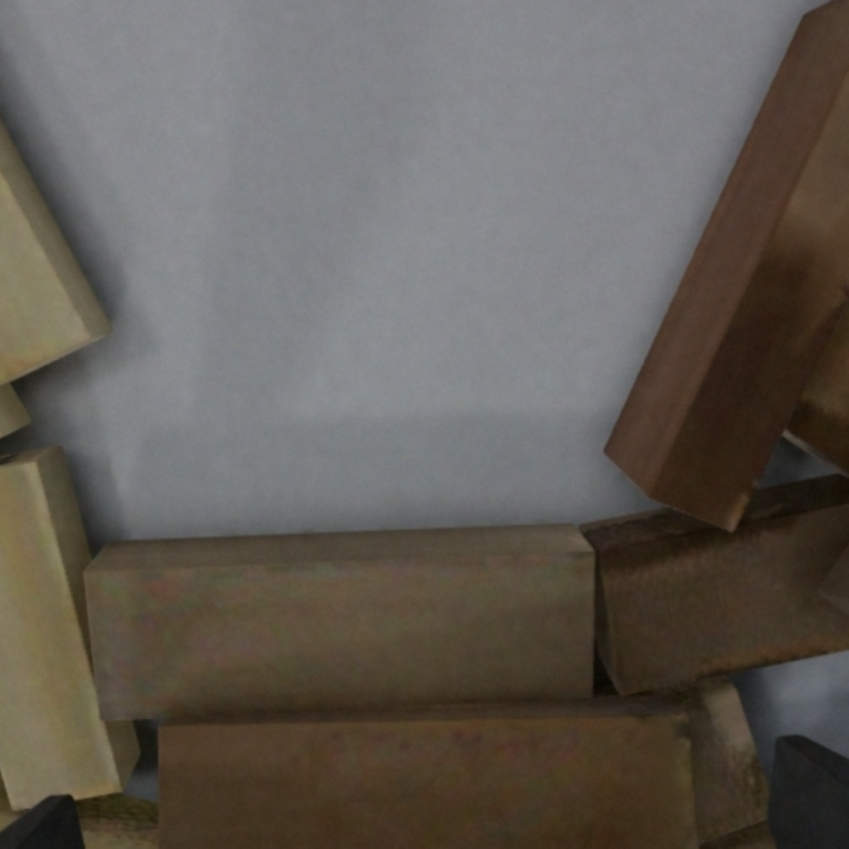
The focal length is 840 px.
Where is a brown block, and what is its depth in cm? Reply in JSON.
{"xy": [260, 591], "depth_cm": 11.5}
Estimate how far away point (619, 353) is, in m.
0.12
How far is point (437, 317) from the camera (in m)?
0.12
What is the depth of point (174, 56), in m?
0.11
